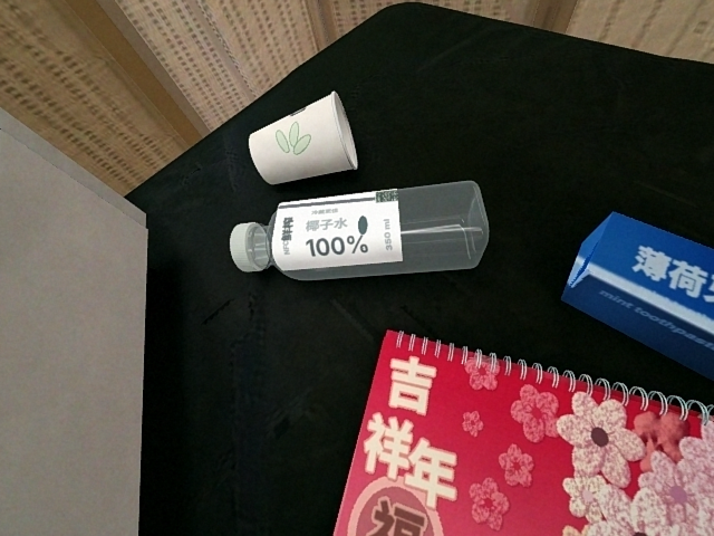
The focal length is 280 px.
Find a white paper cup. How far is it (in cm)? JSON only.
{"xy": [324, 125], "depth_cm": 23.3}
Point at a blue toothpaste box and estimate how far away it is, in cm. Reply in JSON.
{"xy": [665, 313], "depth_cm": 14.8}
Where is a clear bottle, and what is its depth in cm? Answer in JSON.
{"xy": [298, 232], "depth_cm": 19.4}
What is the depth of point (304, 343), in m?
0.21
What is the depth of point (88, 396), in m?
0.14
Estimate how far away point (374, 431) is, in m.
0.17
